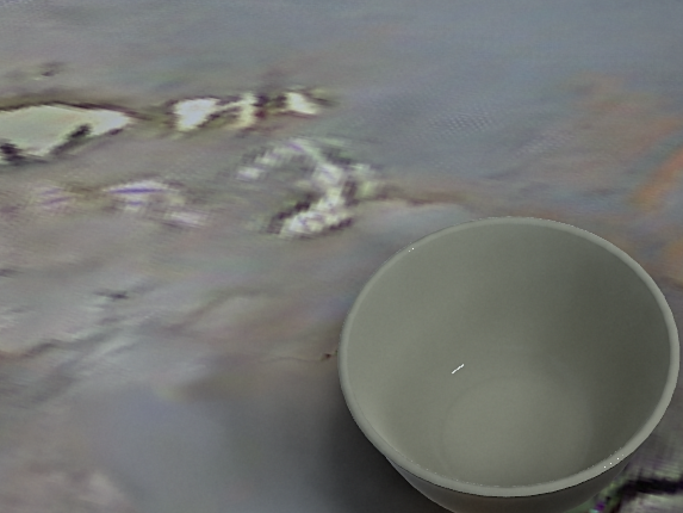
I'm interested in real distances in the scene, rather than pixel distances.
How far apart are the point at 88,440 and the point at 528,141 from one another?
11.7 centimetres

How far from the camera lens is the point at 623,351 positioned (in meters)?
0.371

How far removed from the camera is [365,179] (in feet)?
1.403

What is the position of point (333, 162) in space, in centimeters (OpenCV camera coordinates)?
(-0.2, -2.1, 43.1)

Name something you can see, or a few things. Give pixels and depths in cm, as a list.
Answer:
- tea cup [539, 420]: 37.9 cm

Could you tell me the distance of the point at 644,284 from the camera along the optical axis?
361 millimetres

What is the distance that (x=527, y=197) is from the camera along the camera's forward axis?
1.378 feet

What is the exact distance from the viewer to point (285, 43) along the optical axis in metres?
0.456

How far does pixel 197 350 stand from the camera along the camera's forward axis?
0.403 m

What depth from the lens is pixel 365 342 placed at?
36.5cm

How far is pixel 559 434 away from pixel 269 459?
2.25 inches

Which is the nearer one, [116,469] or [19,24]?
[116,469]

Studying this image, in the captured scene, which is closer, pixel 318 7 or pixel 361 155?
pixel 361 155

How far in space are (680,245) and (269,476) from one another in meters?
0.100

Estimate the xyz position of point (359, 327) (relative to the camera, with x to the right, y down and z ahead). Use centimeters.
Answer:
(0.3, 1.3, 36.3)

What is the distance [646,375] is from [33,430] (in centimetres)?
12.4

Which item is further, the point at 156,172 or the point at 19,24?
the point at 19,24

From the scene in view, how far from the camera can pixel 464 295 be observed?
0.381 m
